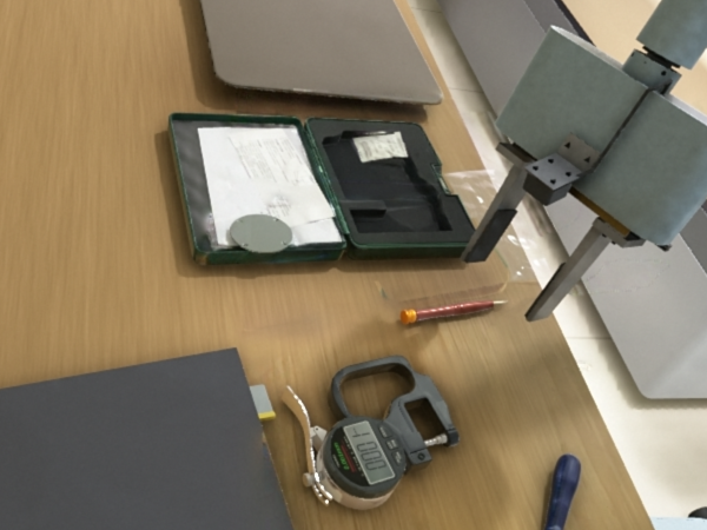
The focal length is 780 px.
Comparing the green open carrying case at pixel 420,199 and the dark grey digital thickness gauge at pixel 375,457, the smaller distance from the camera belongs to the dark grey digital thickness gauge.
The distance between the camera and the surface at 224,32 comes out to 81.0 cm.
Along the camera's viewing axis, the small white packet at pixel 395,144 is 77.5 cm out.
